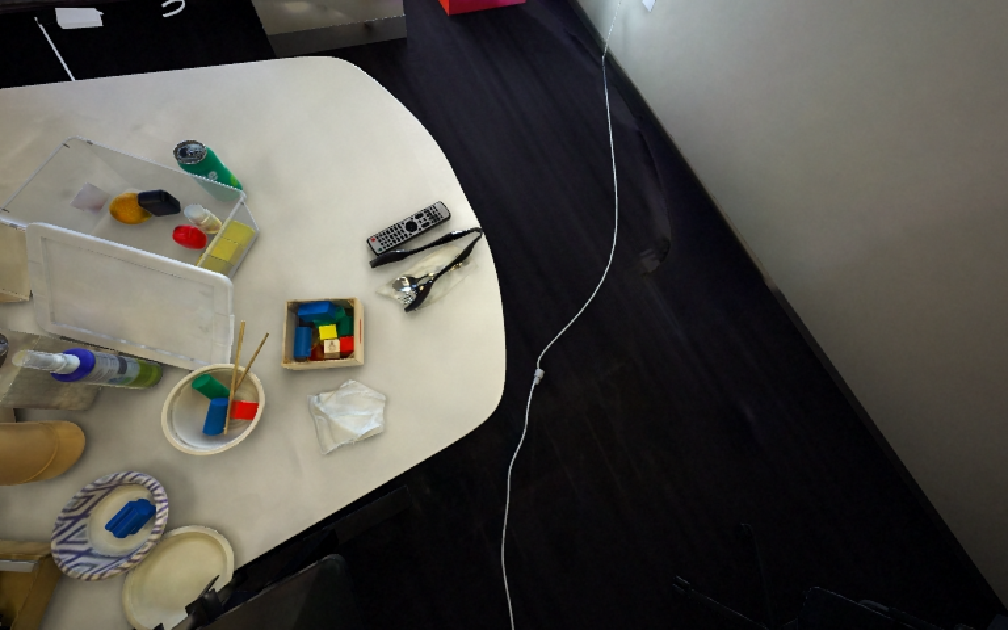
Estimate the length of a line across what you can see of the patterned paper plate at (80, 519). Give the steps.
True size: about 15.2 cm
Opposite edges: (84, 487), (136, 565)
Size in the image = sqrt((136 - 84)^2 + (565 - 487)^2) = 94 px
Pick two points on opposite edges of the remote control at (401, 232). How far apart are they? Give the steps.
True size: about 20.6 cm
Opposite edges: (370, 249), (447, 209)
Size in the image = sqrt((447 - 370)^2 + (249 - 209)^2) = 87 px
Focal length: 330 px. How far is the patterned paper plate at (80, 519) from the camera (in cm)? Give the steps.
Depth = focal length * true size / size in the image = 330 * 15.2 / 94 = 53.4 cm
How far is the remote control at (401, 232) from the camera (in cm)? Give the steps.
Depth = focal length * true size / size in the image = 330 * 20.6 / 87 = 78.1 cm
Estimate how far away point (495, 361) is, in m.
0.741
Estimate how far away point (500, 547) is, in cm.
129.3
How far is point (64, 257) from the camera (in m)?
0.564
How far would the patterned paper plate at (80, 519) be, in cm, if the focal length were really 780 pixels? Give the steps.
Depth = focal length * true size / size in the image = 780 * 15.2 / 94 = 126.1 cm
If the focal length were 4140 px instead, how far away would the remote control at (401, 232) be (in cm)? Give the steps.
Depth = focal length * true size / size in the image = 4140 * 20.6 / 87 = 980.3 cm
